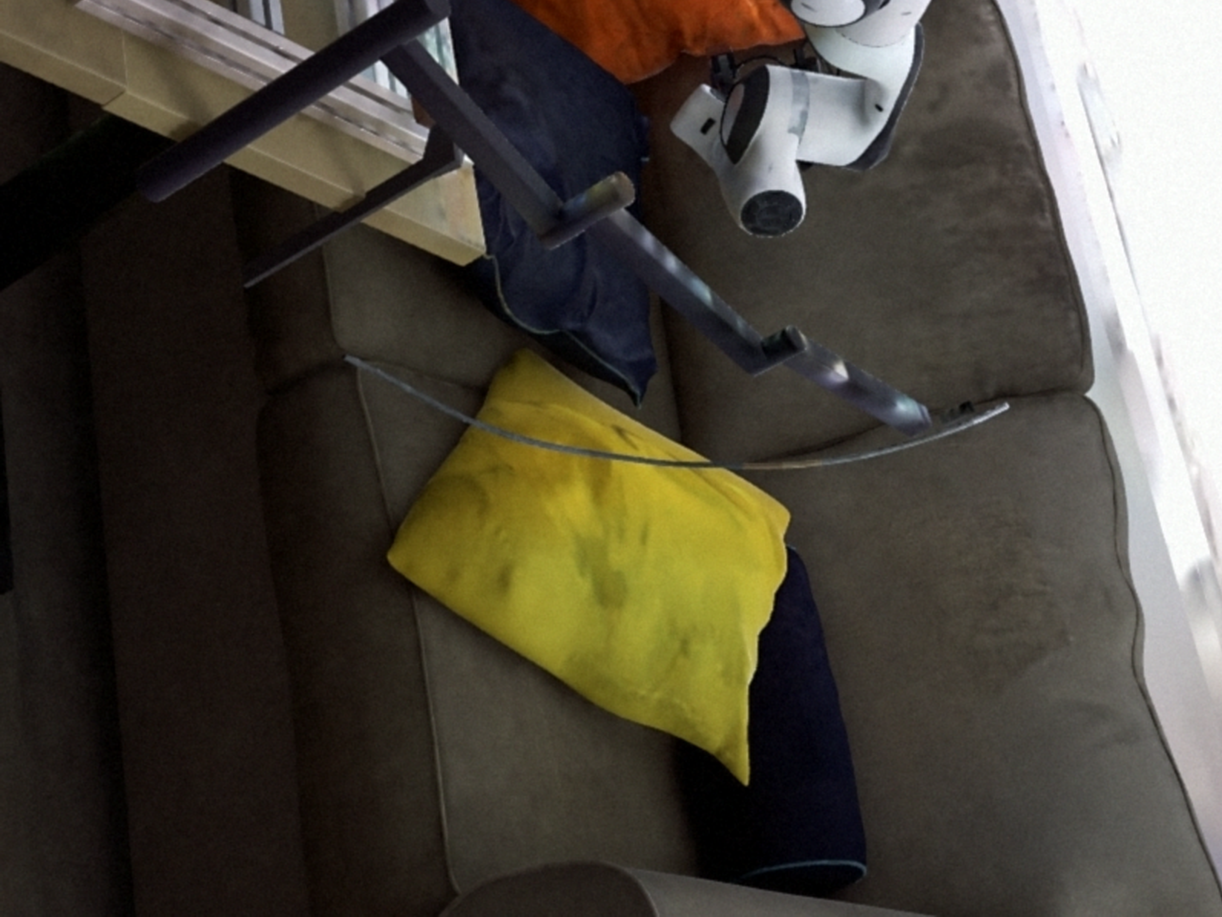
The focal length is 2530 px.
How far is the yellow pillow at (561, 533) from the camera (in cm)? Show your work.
Real size ≈ 37.0 cm
Endpoints: (440, 467), (757, 639)
Size in pixels = sqrt((757 - 440)^2 + (639 - 467)^2) = 361 px
Distance = focal length * real size / size in pixels = 2530 * 37.0 / 361 = 259.3 cm
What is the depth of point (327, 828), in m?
2.355
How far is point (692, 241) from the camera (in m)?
3.038
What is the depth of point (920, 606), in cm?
274.3
